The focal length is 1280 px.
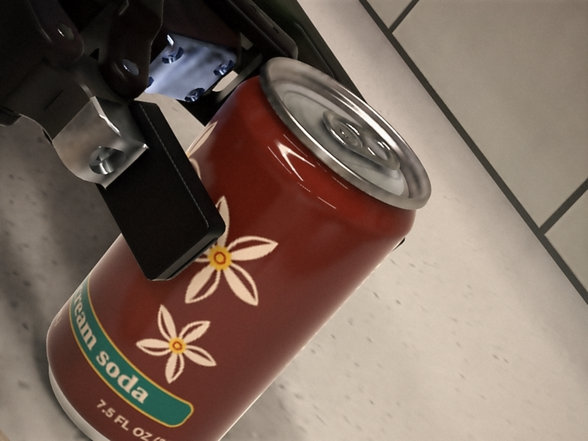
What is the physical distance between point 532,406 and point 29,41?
13.44 inches

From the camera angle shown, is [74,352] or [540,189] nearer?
[74,352]

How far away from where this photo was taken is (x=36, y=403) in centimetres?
33.7

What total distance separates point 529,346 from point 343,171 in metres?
0.331

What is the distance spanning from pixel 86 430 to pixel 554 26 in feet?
1.681

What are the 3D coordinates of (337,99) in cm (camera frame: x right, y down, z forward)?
(1.2, -3.3, 34.3)

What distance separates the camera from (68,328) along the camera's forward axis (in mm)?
337

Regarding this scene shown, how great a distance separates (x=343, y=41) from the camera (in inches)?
31.28

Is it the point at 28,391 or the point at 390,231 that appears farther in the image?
the point at 28,391

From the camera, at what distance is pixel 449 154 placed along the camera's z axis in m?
0.759

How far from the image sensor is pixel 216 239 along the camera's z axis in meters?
0.285

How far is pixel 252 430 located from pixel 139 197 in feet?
0.418

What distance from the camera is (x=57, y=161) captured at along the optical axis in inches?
17.42

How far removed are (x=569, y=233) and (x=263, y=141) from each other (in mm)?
459

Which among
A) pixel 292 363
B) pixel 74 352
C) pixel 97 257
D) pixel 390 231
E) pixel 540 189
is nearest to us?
pixel 390 231

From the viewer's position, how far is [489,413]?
51.8 cm

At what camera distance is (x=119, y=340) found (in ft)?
1.063

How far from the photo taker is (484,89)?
2.620ft

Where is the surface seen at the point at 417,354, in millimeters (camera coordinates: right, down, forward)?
(50, 54, 516)

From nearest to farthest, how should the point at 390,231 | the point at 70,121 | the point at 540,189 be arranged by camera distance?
the point at 70,121
the point at 390,231
the point at 540,189

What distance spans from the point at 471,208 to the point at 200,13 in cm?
38.1

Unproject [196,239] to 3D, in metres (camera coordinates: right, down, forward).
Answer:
(-0.022, 0.004, 0.281)

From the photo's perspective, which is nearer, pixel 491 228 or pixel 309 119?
pixel 309 119
